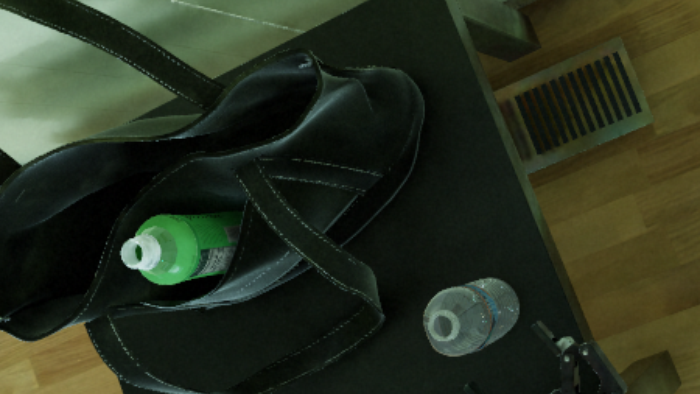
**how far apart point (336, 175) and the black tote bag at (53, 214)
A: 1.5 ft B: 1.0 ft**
B

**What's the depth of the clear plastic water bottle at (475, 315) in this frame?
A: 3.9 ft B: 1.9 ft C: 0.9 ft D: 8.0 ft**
A

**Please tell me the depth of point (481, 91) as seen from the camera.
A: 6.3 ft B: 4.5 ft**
B

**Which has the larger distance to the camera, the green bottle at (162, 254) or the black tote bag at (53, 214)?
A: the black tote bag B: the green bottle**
A

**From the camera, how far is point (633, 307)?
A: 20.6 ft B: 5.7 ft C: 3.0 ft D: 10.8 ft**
B

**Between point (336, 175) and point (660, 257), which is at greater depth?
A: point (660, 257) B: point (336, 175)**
A

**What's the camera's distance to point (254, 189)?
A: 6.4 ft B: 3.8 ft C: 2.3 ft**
B

